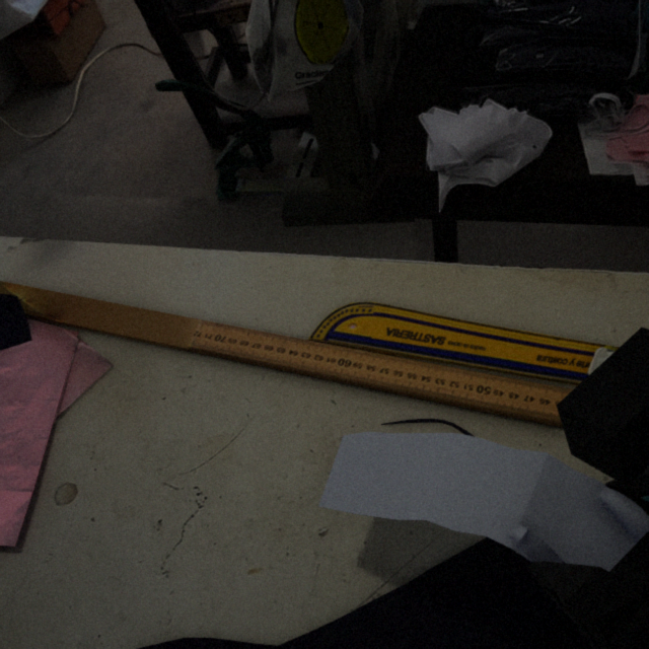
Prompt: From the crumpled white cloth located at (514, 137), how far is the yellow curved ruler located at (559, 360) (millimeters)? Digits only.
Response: 949

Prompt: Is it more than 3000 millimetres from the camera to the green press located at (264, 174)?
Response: No

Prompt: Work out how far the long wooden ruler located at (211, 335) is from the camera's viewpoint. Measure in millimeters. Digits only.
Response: 565

